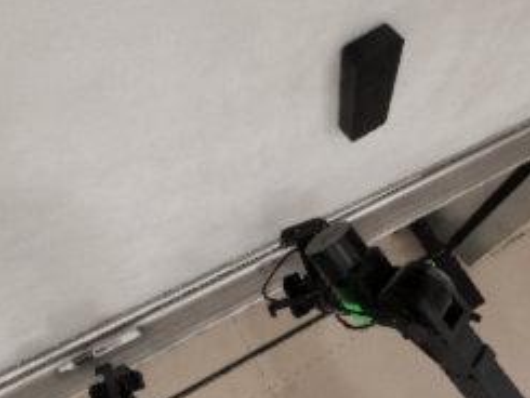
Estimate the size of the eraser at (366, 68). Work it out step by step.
True size ≈ 12.4 cm
Endpoints: (350, 142), (377, 23)
Apparent size = √((377 - 350)² + (142 - 23)²) = 122 px
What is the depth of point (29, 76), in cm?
23.4
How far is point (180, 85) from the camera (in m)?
0.296
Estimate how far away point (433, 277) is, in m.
0.374
